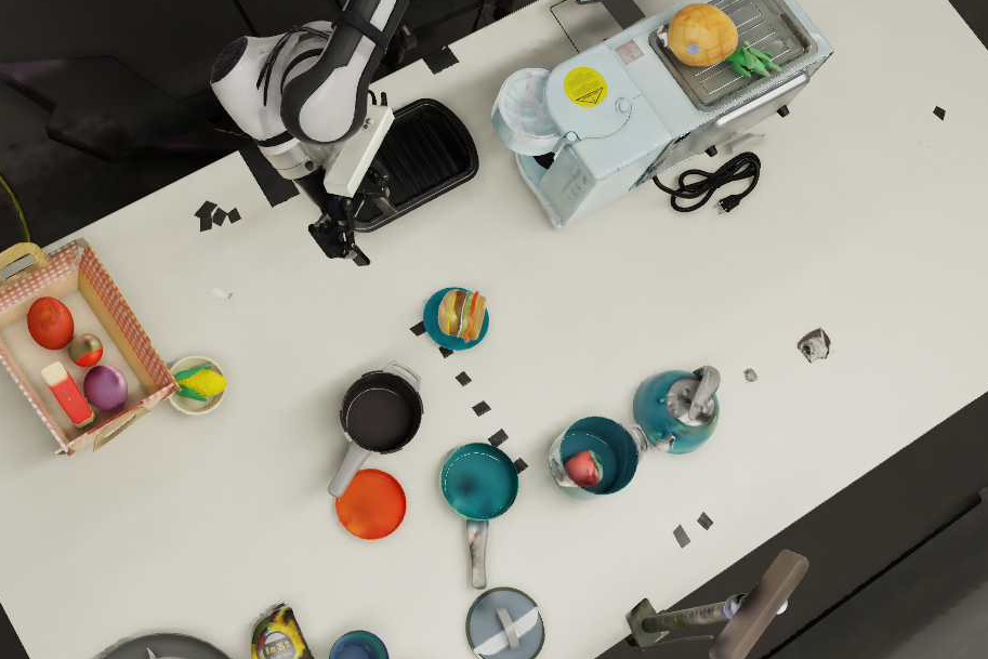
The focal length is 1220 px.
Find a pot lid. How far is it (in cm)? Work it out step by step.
Position in the image: (496, 633)
Edges: (465, 628), (545, 628)
Apparent size = 545 - 465 = 80 px
Actual size ≈ 11.3 cm
Depth = focal length × actual size / apparent size = 1220 × 11.3 / 80 = 172.3 cm
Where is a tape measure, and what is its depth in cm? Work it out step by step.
Position in the image: (269, 655)
Edges: (251, 655), (302, 633)
Apparent size = √((302 - 251)² + (655 - 633)²) = 56 px
Actual size ≈ 7.3 cm
Depth = focal length × actual size / apparent size = 1220 × 7.3 / 56 = 159.0 cm
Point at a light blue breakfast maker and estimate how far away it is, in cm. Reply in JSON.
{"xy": [619, 116], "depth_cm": 172.4}
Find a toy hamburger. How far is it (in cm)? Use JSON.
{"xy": [464, 324], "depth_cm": 175.3}
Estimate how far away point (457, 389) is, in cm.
179.1
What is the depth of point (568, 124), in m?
1.710
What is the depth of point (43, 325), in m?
1.657
